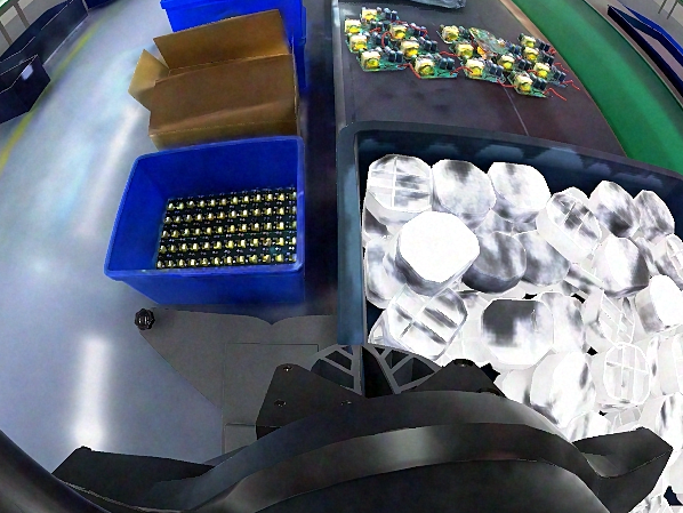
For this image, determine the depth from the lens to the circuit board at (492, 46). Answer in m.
0.352 m.
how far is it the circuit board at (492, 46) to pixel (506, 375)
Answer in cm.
Roughly 39.8 cm.
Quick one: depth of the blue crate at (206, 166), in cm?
Maybe 96.4 cm.
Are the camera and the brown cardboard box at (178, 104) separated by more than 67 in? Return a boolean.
false
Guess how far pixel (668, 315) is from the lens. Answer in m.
Around 0.154 m.
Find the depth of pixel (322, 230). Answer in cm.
About 111.1 cm.
